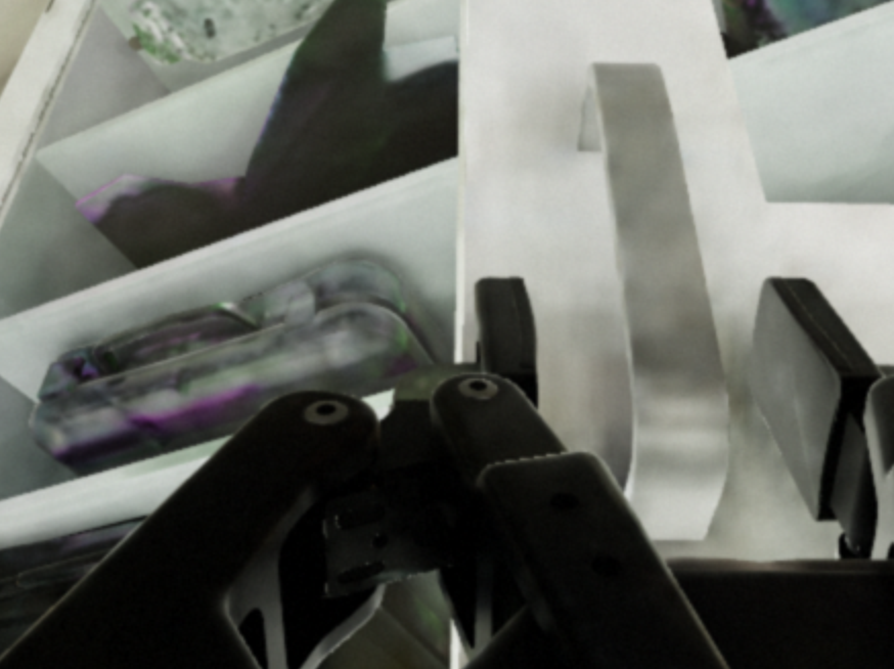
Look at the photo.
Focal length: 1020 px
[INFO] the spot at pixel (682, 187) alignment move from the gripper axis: right: 0.008 m and up: 0.021 m
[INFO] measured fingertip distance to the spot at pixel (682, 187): 0.026 m
